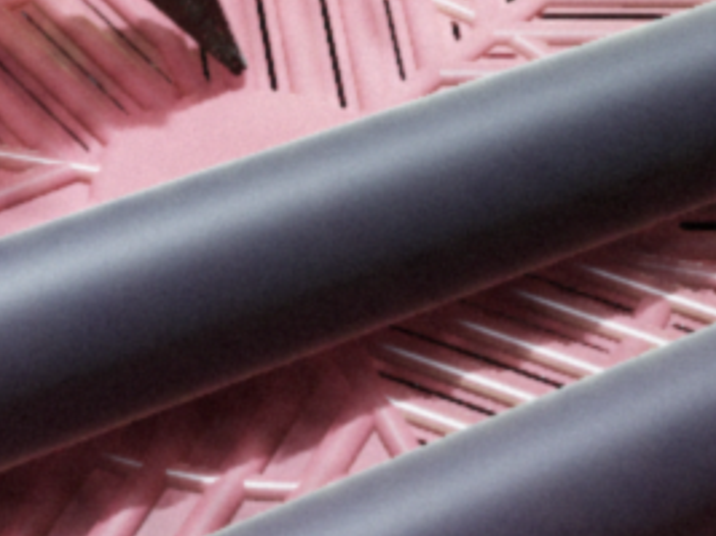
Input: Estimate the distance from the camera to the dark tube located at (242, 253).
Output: 16.2in
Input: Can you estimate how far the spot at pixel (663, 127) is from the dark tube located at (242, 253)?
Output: 2.3in
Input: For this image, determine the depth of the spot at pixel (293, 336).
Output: 16.4in
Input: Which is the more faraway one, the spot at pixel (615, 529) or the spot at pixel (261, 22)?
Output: The spot at pixel (261, 22)
